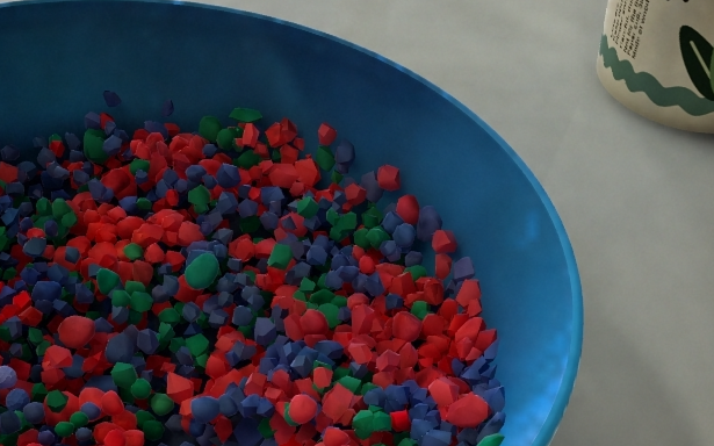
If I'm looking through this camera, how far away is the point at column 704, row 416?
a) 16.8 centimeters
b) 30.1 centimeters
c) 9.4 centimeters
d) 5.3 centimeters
b
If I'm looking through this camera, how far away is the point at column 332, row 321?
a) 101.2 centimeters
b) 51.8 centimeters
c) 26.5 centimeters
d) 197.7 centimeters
c
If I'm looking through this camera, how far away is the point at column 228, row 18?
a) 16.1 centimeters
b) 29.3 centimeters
b
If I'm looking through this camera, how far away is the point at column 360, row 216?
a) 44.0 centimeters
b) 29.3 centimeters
b
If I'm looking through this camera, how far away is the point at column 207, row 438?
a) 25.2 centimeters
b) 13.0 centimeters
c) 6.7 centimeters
a
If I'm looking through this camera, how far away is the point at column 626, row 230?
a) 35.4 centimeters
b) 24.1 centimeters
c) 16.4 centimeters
a
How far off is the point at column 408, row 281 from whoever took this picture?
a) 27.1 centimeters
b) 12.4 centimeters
a
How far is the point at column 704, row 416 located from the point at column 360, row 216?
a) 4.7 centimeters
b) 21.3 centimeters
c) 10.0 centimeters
c
